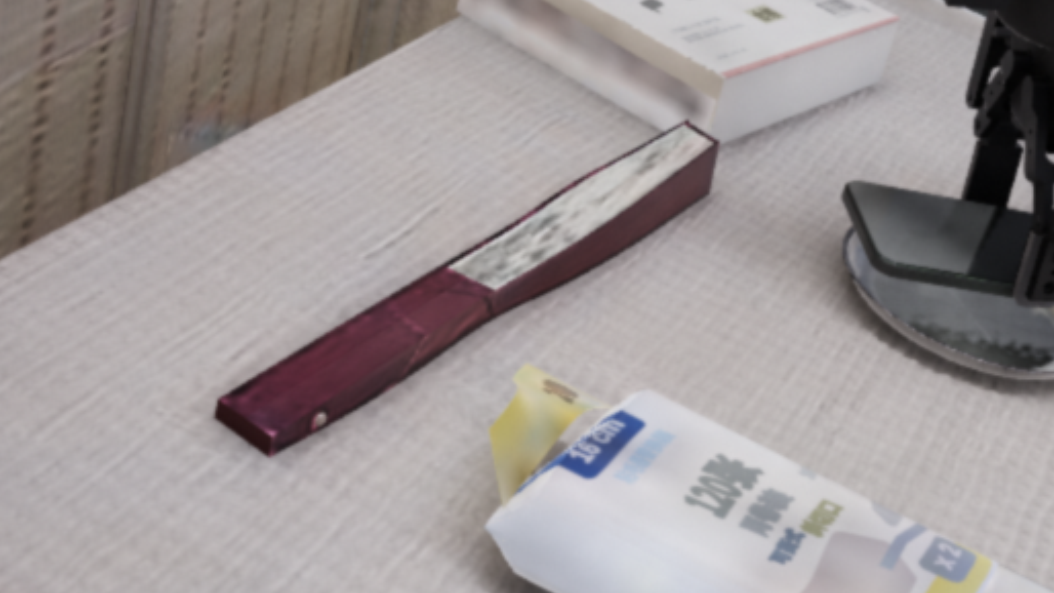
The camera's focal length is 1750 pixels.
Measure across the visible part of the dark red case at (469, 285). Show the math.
Real size ≈ 3.1 cm
Opposite edges: (453, 257), (490, 319)
Size in the image = √((490 - 453)² + (319 - 257)²) = 72 px
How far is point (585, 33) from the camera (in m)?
0.922
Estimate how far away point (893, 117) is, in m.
1.030
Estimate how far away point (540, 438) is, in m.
0.582
